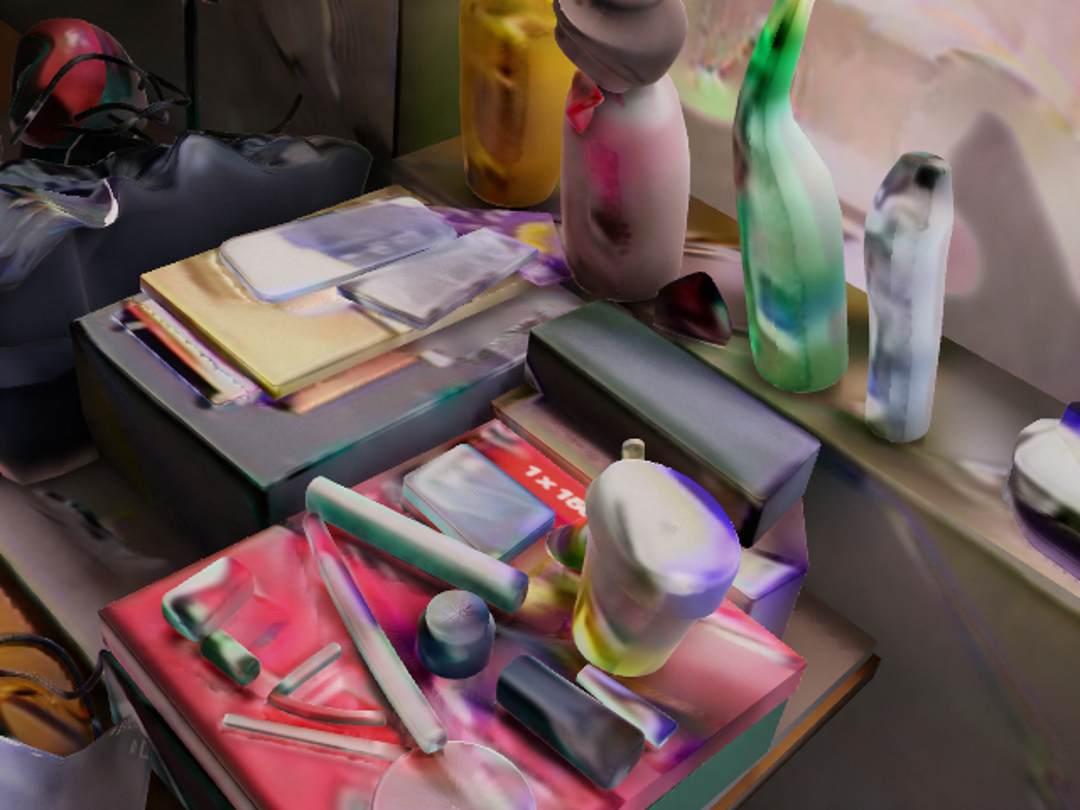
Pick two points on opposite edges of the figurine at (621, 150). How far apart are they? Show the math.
True size ≈ 7.0 cm
Edge pixels: (562, 151), (688, 149)
Size in the image = √((688 - 562)² + (151 - 149)²) = 126 px
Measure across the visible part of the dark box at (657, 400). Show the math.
True size ≈ 16.7 cm
Edge pixels: (551, 319), (794, 504)
Size in the image = √((794 - 551)² + (504 - 319)²) = 305 px
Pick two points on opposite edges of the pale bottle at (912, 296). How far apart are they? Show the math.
True size ≈ 3.7 cm
Edge pixels: (867, 292), (943, 300)
Size in the image = √((943 - 867)² + (300 - 292)²) = 76 px
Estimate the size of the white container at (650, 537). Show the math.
True size ≈ 9.4 cm
Edge pixels: (646, 674), (669, 467)
Size in the image = √((669 - 646)² + (674 - 467)²) = 208 px
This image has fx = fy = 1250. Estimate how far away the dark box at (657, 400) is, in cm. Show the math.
Depth = focal length · true size / size in the image = 1250 · 16.7 / 305 = 68.4 cm
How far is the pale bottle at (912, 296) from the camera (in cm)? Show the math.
Depth = focal length · true size / size in the image = 1250 · 3.7 / 76 = 60.9 cm
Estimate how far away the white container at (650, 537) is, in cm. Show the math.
Depth = focal length · true size / size in the image = 1250 · 9.4 / 208 = 56.5 cm
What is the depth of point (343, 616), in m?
0.550
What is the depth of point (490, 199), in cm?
80.2
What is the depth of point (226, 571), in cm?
55.1
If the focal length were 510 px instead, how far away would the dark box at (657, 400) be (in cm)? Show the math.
Depth = focal length · true size / size in the image = 510 · 16.7 / 305 = 27.9 cm
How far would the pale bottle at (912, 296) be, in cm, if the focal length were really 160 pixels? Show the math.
Depth = focal length · true size / size in the image = 160 · 3.7 / 76 = 7.8 cm
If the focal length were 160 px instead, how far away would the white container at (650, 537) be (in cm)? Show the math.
Depth = focal length · true size / size in the image = 160 · 9.4 / 208 = 7.2 cm
